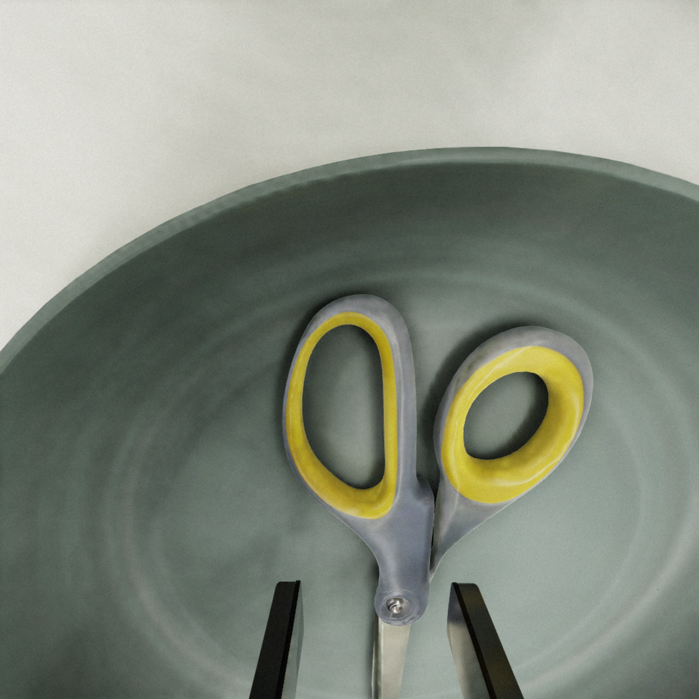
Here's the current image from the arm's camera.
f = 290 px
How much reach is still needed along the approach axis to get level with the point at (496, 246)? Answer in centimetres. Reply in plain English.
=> Counting only the direction the gripper points, the point at (496, 246) is ahead of the jaw tips by 0.7 cm.
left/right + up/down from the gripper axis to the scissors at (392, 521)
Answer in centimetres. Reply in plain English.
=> To line the gripper up with the scissors at (392, 521) in its own frame, it should move 0.6 cm right and 2.1 cm up.
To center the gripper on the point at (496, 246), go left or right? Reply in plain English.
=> With respect to the fingers, the point at (496, 246) is located on the right.
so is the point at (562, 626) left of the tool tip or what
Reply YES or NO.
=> NO
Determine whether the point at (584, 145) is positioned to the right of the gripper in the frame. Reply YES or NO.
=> YES
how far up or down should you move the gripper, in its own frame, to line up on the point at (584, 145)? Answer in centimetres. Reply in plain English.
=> In gripper coordinates, the vertical correction needed to align with the point at (584, 145) is 12.9 cm up.
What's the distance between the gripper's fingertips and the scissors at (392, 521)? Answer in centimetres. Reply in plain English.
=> The gap between the jaw tips and the scissors at (392, 521) is about 2.3 cm.
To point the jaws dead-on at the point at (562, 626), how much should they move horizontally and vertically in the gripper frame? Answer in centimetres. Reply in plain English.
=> In the gripper frame, pointing the fingers straight at the point at (562, 626) calls for a shift of 8.5 cm right and 5.3 cm down.
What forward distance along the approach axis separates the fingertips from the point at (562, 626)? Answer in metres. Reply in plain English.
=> Projected onto the approach axis, the distance from the fingertips to the point at (562, 626) comes to 0.024 m.
